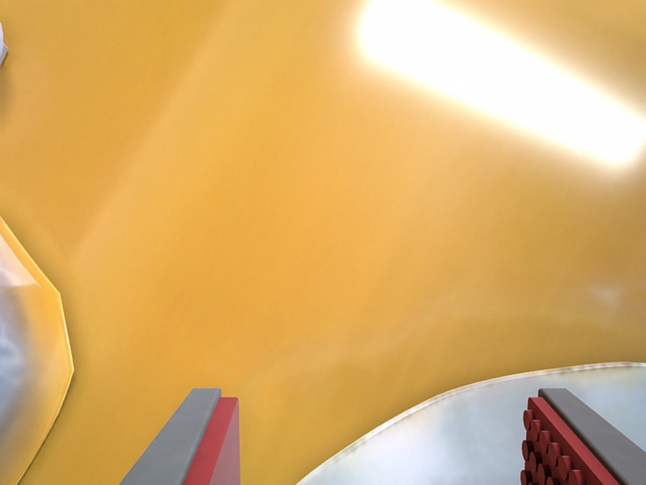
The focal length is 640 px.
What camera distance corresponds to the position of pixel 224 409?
9.8 cm

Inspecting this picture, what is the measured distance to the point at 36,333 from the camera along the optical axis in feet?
0.485

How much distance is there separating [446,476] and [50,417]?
9.5 cm

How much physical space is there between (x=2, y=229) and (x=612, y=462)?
5.41 inches

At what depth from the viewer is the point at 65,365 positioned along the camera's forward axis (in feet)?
0.505

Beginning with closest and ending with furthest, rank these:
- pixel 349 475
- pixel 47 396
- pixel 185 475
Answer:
pixel 185 475 < pixel 349 475 < pixel 47 396

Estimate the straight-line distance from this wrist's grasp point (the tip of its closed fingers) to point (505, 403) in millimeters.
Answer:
44

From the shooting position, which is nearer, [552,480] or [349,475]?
[552,480]

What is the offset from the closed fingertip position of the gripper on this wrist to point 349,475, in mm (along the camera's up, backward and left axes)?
(-12, -26, 4)

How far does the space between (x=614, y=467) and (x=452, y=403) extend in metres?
0.063

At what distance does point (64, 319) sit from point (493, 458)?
10.6 cm

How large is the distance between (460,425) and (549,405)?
0.148 feet

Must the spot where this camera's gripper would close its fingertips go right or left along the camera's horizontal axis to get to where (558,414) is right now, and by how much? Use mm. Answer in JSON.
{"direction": "right", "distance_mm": 26}

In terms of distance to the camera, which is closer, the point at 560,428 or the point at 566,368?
the point at 560,428

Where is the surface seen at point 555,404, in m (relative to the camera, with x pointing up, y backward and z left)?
(-0.025, -0.098, -0.036)

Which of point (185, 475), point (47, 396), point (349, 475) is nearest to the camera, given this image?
point (185, 475)

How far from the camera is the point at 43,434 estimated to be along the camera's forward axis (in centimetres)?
15.6

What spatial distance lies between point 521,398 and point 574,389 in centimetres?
1.1

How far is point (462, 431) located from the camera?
142 mm

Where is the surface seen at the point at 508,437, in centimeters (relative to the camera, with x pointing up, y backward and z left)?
(-4.3, -14.1, -4.1)

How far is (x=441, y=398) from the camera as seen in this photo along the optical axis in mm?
140

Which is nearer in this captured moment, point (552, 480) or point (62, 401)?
point (552, 480)

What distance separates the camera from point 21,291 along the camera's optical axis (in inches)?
5.76

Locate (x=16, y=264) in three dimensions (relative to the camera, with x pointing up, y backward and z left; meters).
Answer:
(-0.005, -0.149, 0.071)

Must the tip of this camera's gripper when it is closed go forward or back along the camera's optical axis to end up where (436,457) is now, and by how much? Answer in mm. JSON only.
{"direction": "forward", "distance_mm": 36}

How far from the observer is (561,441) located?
0.090m

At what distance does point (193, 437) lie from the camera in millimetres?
87
